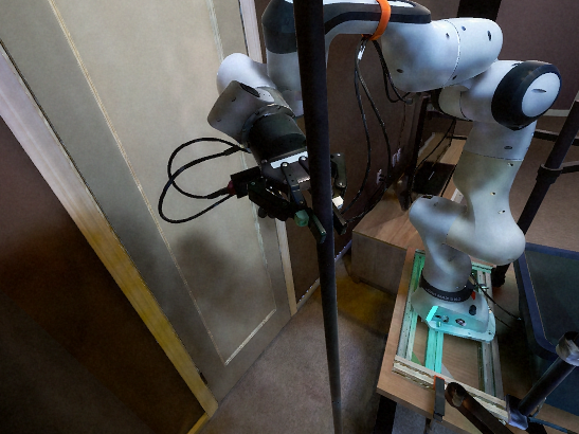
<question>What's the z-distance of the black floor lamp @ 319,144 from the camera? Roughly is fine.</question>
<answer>Roughly 24 cm</answer>
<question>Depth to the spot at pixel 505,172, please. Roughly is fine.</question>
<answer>Roughly 59 cm</answer>
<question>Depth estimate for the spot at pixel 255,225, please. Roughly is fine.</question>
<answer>Roughly 118 cm</answer>
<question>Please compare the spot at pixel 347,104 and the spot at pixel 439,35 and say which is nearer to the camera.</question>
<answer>The spot at pixel 439,35</answer>
